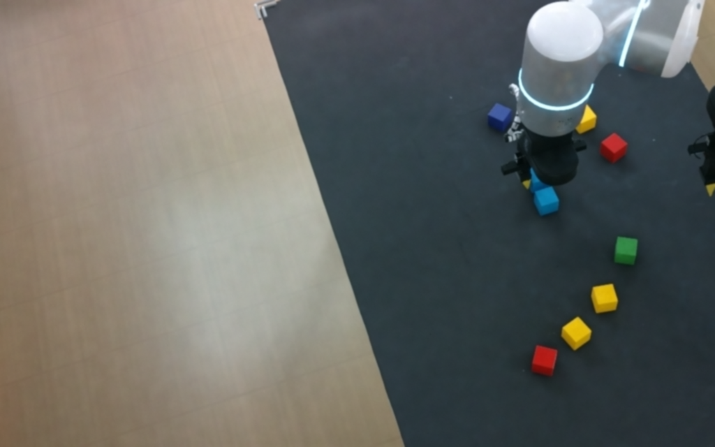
How much distance separates the camera from the yellow cube at (577, 337), in metres? Just the number.
1.43
Is the spot at (269, 31) in excess of 1 m from the lens?
Yes
Give me the range from the camera to the blue-violet cube at (498, 116). I need it in metres. Just the number.
1.66
Find the distance between the spot at (86, 367) and the blue cube at (549, 200). I need it in metres. Just the number.
1.34
What's the distance from my viewpoint to the blue cube at (549, 200), in metres? Just the number.
1.56
I want to know how far the spot at (579, 110) is from the camera. I need it in metres. Just the number.
1.36
